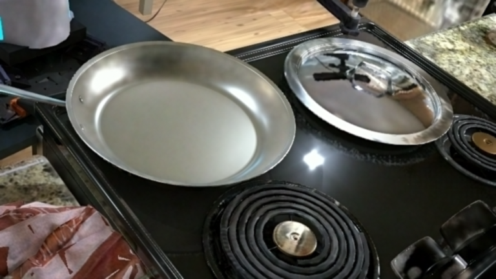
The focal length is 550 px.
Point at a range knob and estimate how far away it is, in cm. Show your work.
Position in the image: (436, 260)
Endpoints: (395, 257), (460, 257)
Span in the image = 460 − 395 = 65 px
Physical span ≈ 4.7 cm
Distance = focal length × physical span / span in the image = 550 × 4.7 / 65 = 39.8 cm
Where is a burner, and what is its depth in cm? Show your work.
Position in the image: (296, 237)
Endpoints: (220, 229), (357, 229)
Span in the image = 357 − 220 = 137 px
Physical span ≈ 18.3 cm
Distance = focal length × physical span / span in the image = 550 × 18.3 / 137 = 73.5 cm
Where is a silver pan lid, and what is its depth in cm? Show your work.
Position in the image: (354, 103)
Endpoints: (286, 58), (451, 124)
Span in the image = √((451 − 286)² + (124 − 58)²) = 178 px
Physical span ≈ 30.9 cm
Distance = focal length × physical span / span in the image = 550 × 30.9 / 178 = 95.5 cm
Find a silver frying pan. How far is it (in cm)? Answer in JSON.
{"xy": [169, 109], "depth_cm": 81.7}
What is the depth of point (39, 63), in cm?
105.9
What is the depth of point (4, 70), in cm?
100.5
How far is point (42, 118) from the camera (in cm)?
77.1
